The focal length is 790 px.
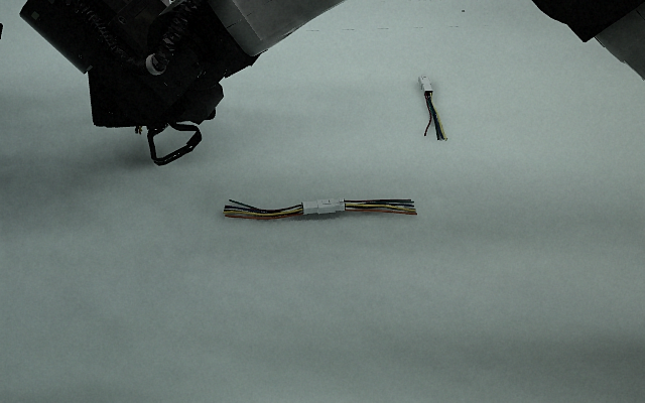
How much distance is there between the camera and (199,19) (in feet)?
1.61

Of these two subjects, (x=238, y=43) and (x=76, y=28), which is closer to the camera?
(x=238, y=43)

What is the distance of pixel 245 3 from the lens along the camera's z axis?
0.48m

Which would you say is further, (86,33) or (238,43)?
(86,33)

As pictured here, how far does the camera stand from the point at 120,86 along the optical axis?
551 mm

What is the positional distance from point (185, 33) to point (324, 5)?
91mm

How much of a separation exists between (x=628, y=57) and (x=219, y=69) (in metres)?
0.25

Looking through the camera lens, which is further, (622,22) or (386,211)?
(386,211)

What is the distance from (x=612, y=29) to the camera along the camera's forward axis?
41.2 centimetres

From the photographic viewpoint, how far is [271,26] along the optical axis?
48.5 cm

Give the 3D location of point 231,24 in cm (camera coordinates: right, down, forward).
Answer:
(-5.7, -11.0, 48.8)

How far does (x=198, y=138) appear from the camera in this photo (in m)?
0.59

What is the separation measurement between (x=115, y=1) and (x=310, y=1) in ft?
0.48

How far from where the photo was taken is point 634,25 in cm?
40.6

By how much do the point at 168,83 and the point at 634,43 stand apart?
0.28 meters

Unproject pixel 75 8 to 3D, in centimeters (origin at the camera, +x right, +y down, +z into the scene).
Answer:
(-16.3, -12.7, 51.7)

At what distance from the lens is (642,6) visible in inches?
15.70

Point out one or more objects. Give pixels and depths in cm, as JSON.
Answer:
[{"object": "multicolour socket cable", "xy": [324, 204], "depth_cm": 64.8}]
